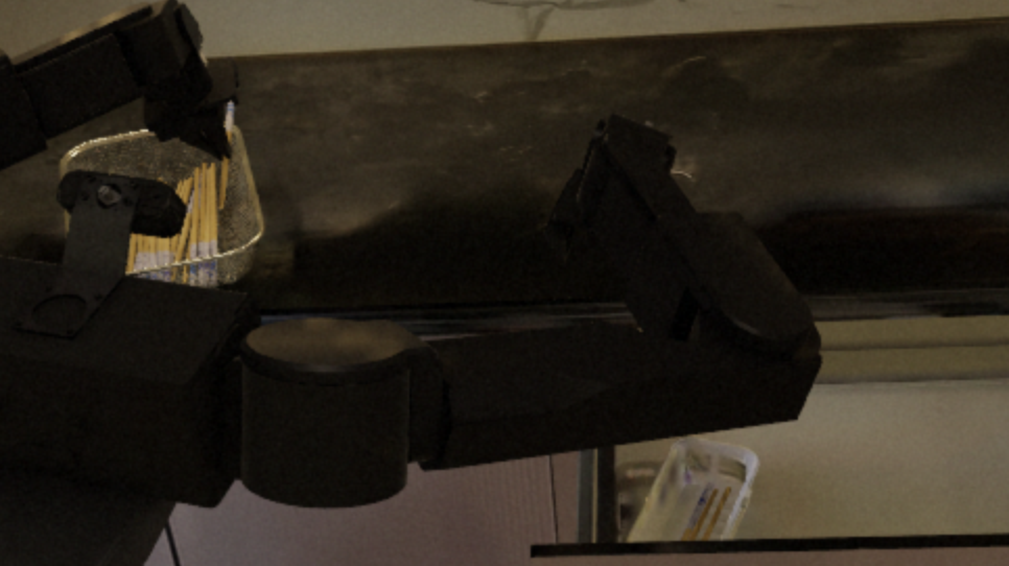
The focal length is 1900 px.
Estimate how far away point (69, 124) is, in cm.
183.9
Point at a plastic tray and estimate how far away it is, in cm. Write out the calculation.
Position in the image: (679, 485)
Endpoints: (656, 479), (741, 520)
Span in the image = sqrt((741 - 656)**2 + (520 - 479)**2) = 94 px
Physical span ~ 10.0 cm
Distance from the camera = focal length * physical span / span in the image = 1900 * 10.0 / 94 = 202.1 cm
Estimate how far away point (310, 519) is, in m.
2.283
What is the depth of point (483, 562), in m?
2.315
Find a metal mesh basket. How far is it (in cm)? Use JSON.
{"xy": [251, 211], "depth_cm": 212.3}
